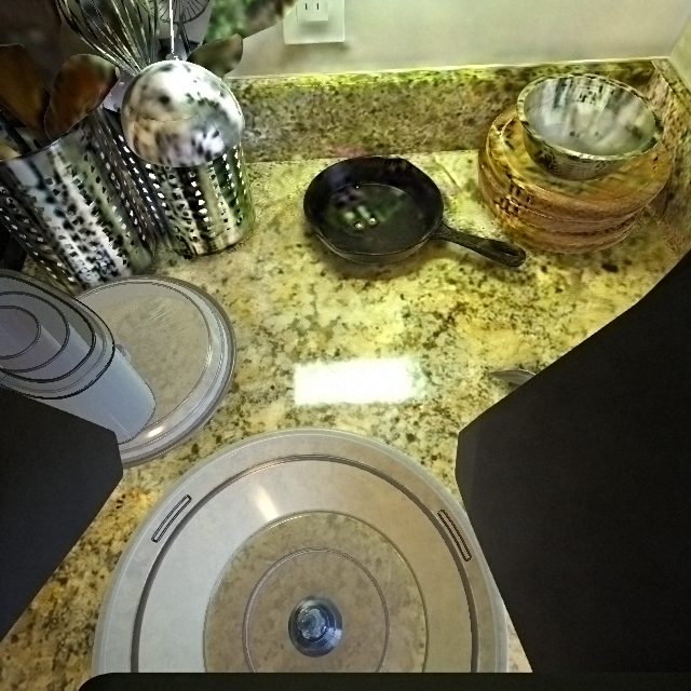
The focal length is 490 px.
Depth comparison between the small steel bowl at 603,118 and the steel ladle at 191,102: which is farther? the small steel bowl
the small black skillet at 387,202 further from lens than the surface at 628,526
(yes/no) yes
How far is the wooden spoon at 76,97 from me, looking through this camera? 14.9 inches
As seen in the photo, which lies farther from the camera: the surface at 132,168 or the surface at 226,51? the surface at 132,168
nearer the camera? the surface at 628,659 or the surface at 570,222 the surface at 628,659
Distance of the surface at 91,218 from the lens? 17.9 inches
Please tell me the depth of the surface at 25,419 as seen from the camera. 3.1 inches
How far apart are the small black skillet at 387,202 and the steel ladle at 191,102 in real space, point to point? 12.3 inches
